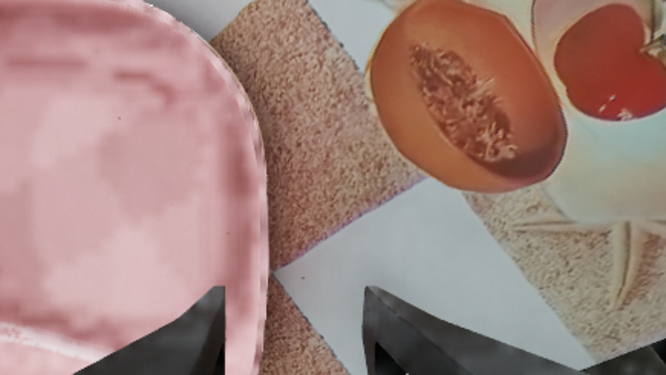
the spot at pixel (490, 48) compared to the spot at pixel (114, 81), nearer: spot at pixel (490, 48)
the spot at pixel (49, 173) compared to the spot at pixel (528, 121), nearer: spot at pixel (528, 121)
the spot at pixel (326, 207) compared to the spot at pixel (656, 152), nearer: spot at pixel (656, 152)
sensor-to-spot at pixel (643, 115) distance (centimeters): 16.0
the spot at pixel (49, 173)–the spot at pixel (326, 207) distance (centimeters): 9.6
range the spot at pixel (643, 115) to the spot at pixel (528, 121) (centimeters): 2.4
